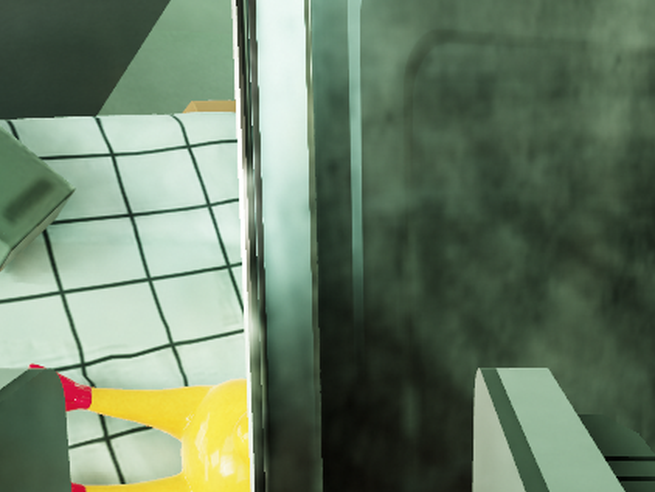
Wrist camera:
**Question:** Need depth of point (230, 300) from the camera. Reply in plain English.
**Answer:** That's 513 mm.

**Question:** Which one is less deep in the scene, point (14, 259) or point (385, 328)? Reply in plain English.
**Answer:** That's point (385, 328).

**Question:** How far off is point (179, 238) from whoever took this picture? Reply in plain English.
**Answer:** 514 mm.

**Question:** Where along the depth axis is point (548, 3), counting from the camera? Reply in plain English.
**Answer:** 160 mm from the camera.

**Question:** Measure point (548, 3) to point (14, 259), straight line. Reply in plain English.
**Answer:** My estimate is 358 mm.

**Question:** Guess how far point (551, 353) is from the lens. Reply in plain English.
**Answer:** Somewhere near 171 mm.

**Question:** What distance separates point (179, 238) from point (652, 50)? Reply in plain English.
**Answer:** About 362 mm apart.

